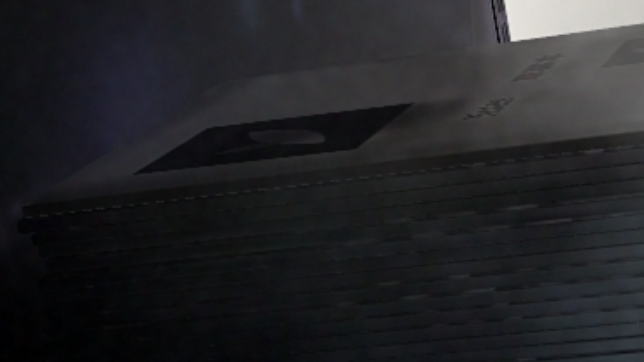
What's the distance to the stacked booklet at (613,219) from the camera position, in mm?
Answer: 536 mm
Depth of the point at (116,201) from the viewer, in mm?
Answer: 581 mm
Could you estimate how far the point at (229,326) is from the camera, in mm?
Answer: 576 mm
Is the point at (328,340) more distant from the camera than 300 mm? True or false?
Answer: True
